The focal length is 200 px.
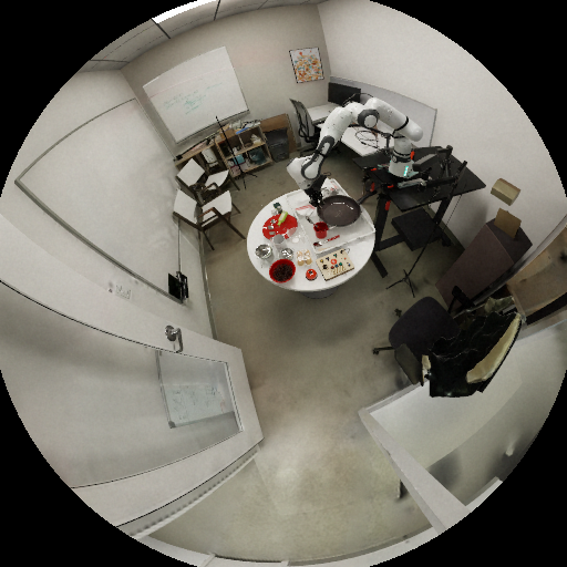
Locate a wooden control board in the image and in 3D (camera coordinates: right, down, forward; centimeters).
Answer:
(331, 268), at (28.2, -8.8, 117.1)

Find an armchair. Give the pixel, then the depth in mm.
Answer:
[224, 203], 2241 mm

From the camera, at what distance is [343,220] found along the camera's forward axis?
4.347 feet

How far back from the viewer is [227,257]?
2385mm

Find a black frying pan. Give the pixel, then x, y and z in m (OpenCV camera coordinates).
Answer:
(339, 207), at (0.409, -0.555, 1.385)

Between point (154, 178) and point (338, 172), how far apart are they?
8.064ft

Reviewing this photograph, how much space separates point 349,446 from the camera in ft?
4.172

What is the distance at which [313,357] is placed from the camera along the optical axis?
169.3 centimetres

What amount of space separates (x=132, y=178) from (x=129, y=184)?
11.3 cm

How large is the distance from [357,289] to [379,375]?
0.829m

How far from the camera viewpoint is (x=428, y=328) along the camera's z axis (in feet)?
3.729

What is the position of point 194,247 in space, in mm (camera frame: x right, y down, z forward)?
(-1090, -440, 2307)

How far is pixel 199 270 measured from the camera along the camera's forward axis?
2.231 m

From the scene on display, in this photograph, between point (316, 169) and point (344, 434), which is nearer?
point (316, 169)

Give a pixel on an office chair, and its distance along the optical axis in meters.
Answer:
(416, 342), 1.112 meters

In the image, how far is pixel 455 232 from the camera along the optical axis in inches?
66.32

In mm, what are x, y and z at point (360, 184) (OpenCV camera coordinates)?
(1059, -1364, 2445)

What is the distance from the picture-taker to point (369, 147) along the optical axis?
5.530ft

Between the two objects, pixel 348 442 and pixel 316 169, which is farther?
pixel 348 442

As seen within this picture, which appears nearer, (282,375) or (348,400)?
(348,400)

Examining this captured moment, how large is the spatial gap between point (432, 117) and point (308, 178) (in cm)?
172.6

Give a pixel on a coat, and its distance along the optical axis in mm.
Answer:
[461,378], 631 mm
